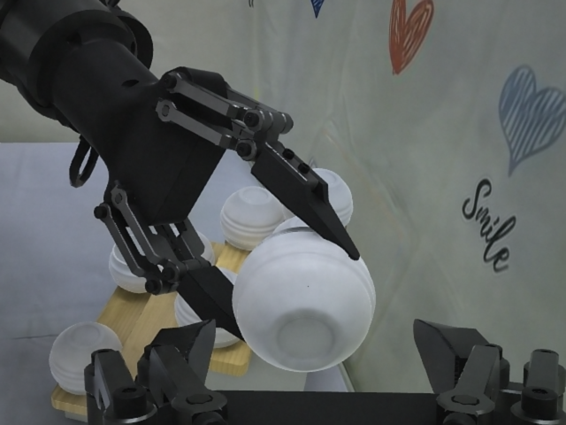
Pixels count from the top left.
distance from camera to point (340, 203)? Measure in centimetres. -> Roughly 51.5 cm.
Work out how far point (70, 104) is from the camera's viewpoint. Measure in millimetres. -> Point (70, 104) sits about 316 mm away.
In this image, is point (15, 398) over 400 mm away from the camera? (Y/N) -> Y.
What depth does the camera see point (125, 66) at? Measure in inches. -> Roughly 12.4 in from the viewpoint.
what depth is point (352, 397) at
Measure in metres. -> 0.140 m or so.
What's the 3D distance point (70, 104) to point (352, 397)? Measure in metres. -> Close to 0.235 m.
